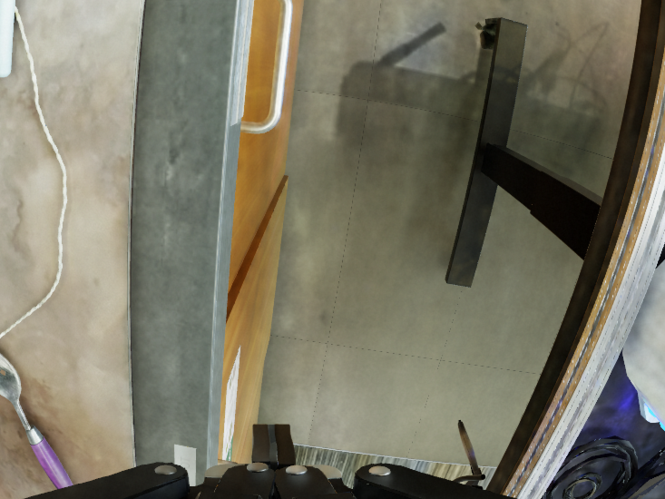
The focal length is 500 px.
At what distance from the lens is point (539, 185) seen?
0.71 m

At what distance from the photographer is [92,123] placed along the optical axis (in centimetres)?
22.2

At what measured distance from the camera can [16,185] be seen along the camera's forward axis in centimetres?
23.2

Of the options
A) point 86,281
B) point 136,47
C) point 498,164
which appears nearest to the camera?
point 136,47

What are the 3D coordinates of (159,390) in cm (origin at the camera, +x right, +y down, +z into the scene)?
(-10.5, 8.5, 28.1)

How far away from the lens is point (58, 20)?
203 millimetres

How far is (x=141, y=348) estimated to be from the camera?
10.67 inches

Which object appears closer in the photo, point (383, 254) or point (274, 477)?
point (274, 477)

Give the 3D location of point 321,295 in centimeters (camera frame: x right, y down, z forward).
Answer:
(-2.6, 11.0, 120.1)

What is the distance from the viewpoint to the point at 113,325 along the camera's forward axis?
261mm

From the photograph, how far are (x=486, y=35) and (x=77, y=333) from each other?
3.195 feet

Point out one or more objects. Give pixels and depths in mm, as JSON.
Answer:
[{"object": "string", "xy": [35, 86], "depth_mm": 213}]

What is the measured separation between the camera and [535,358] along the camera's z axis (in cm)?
125.7

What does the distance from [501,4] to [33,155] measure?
1.03 metres

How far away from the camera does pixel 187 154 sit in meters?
0.23

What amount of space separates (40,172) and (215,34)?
0.12m

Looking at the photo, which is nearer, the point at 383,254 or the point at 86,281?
the point at 86,281

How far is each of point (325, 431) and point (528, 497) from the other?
102.8cm
